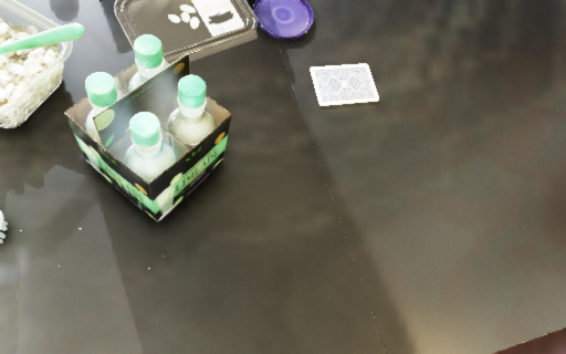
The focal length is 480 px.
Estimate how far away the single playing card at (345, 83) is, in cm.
70.4
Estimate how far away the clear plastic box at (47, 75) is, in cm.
54.3
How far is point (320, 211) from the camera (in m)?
0.585
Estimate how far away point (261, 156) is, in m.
0.602
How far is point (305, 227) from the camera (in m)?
0.573
